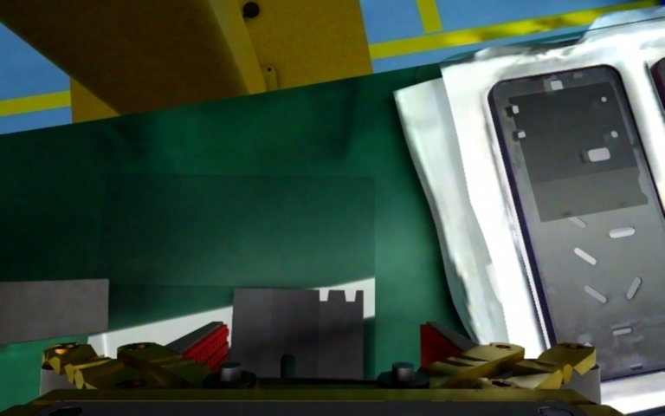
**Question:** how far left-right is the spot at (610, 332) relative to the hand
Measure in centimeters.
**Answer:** right: 14.2 cm

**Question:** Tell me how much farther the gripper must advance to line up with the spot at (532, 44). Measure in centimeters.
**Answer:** about 3.4 cm

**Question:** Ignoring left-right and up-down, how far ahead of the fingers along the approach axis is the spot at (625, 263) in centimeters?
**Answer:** about 2.5 cm

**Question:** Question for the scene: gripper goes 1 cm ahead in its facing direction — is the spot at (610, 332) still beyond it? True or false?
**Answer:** true

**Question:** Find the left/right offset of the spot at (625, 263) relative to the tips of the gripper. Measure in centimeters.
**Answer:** right: 15.4 cm

